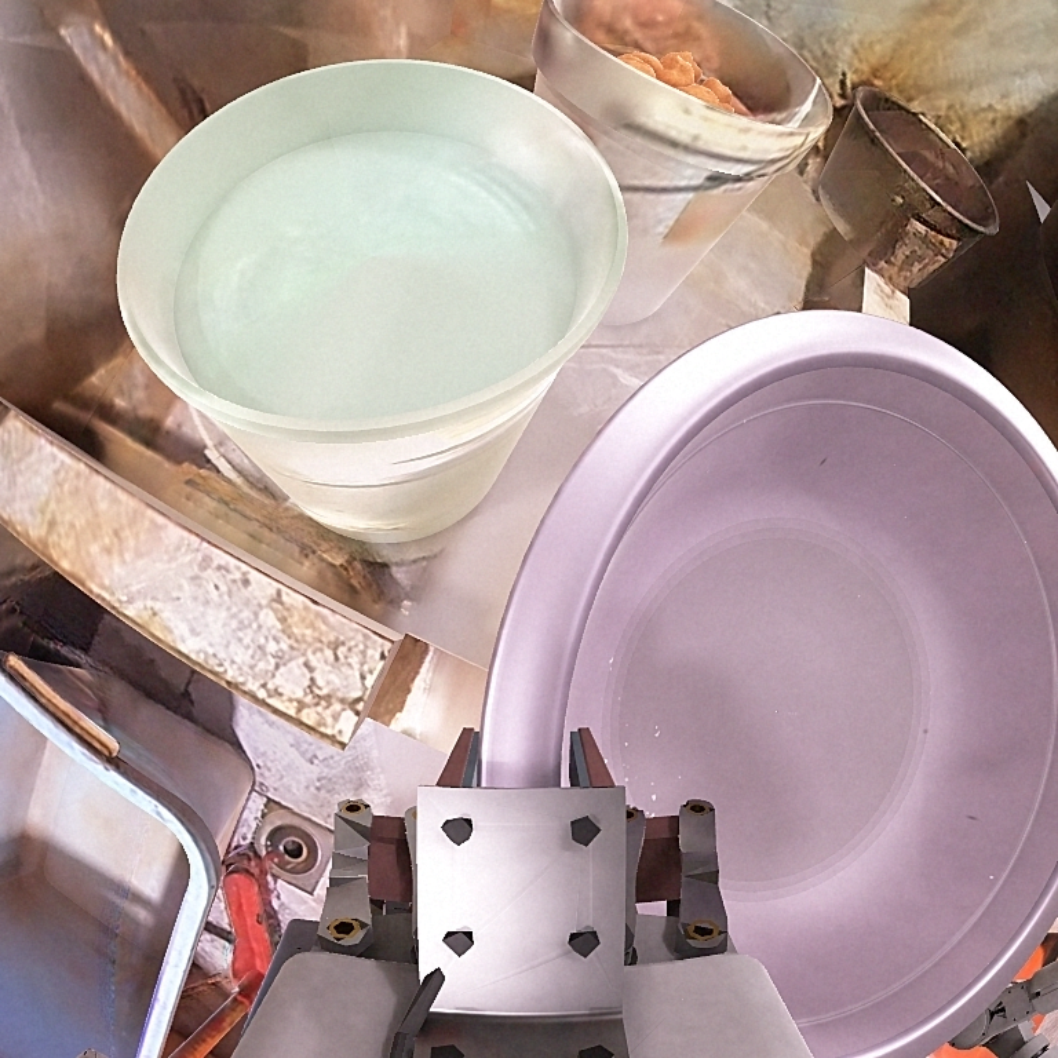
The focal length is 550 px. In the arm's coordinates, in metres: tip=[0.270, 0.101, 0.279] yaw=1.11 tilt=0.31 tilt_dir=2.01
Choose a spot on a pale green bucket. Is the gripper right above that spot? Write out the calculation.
Pale green bucket: pixel (299, 218)
Where the gripper would land: (468, 688)
Offset right in the picture ≈ -0.139 m
Offset up in the picture ≈ 0.313 m
Picture right, in the arm's axes = (cos(yaw), sin(yaw)) = (cos(1.11), sin(1.11)) = (0.445, 0.896)
Picture up, in the arm's axes = (-sin(yaw), cos(yaw)) = (-0.896, 0.445)
Move = offset right × picture right + offset up × picture up = -0.139 × (0.445, 0.896) + 0.313 × (-0.896, 0.445) = (-0.342, 0.015) m
Goal = tip + move = (0.270, 0.101) + (-0.342, 0.015) = (-0.072, 0.116) m
Length of the move = √((-0.342)² + 0.015²) = 0.342 m
Lined up (within 0.02 m)? 0.342 ≥ 0.02, so no
